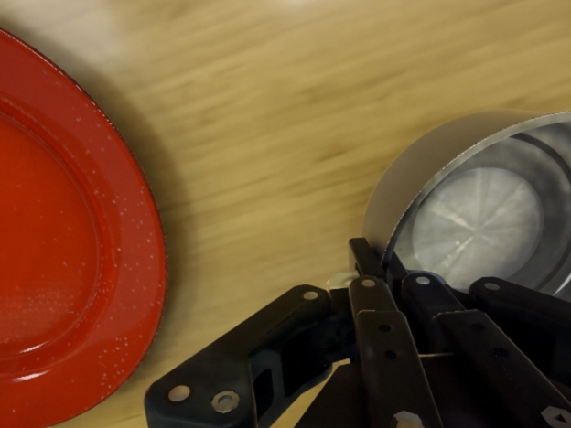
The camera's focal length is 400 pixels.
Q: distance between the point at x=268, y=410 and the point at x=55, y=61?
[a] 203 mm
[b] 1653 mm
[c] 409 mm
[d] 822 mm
[a] 203 mm
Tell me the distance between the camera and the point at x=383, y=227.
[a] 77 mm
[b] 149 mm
[b] 149 mm
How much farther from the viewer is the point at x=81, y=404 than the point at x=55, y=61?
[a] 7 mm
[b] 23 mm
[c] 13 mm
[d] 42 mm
[d] 42 mm
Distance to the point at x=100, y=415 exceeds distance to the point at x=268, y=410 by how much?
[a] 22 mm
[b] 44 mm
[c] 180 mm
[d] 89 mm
[c] 180 mm
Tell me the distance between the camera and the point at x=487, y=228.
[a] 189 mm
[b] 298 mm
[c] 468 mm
[a] 189 mm
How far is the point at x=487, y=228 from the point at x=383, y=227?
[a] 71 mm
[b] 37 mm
[a] 71 mm
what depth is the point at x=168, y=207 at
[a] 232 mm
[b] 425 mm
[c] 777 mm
[a] 232 mm
